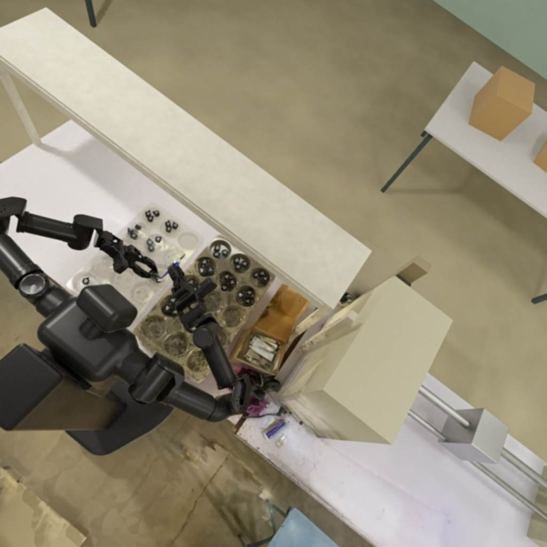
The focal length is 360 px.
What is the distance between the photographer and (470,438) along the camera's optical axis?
1569 millimetres

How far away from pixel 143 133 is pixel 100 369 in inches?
36.01

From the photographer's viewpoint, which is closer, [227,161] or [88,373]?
[88,373]

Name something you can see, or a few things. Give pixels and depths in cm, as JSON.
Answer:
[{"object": "beige machine", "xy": [362, 395], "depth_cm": 118.1}, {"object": "brown cardboard box", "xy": [282, 318], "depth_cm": 179.2}, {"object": "blue metal chair", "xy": [302, 533], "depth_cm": 179.8}]

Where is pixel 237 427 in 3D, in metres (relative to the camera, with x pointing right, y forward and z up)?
(-0.161, 1.647, -0.698)

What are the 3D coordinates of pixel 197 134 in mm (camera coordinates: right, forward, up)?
(-311, 1488, 569)

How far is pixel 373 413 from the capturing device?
3.828 feet

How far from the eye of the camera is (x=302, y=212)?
1.462 metres

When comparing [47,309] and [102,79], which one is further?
[102,79]

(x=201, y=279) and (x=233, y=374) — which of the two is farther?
(x=201, y=279)

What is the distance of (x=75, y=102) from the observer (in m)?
1.408

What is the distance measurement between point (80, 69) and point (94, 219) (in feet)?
2.109

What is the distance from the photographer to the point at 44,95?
4.689 ft

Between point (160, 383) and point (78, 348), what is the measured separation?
25.3 centimetres

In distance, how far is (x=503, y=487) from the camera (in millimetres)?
1694

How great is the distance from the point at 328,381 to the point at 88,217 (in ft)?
3.434

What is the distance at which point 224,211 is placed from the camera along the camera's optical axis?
1.379 meters

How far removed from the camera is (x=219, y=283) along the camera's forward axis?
168.8 cm
